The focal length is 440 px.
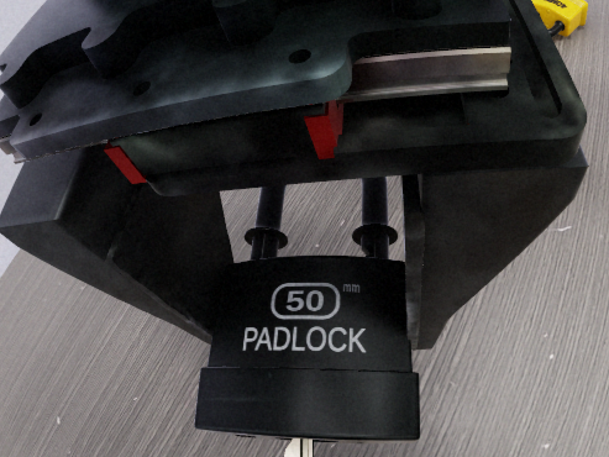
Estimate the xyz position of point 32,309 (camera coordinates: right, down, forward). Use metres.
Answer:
(-0.245, 0.072, 0.342)

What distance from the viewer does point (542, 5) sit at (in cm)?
30.9

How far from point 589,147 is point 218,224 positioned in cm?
24.8

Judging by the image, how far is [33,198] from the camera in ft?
0.25

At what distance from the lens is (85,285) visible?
33.3 cm

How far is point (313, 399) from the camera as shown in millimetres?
97

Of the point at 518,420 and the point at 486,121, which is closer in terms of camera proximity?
the point at 486,121

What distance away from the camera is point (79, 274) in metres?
0.09

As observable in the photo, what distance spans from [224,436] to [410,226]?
0.676ft

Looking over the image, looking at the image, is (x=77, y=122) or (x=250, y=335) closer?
(x=77, y=122)

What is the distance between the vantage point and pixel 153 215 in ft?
0.32

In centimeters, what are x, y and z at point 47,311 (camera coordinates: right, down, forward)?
(-22.2, 7.1, 33.3)

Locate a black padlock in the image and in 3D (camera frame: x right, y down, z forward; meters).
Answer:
(351,357), at (0.011, 0.031, 0.101)

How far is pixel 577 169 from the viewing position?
0.05m

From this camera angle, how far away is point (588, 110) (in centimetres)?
26.2

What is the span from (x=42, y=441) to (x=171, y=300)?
263mm

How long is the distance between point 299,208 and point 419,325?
0.684ft
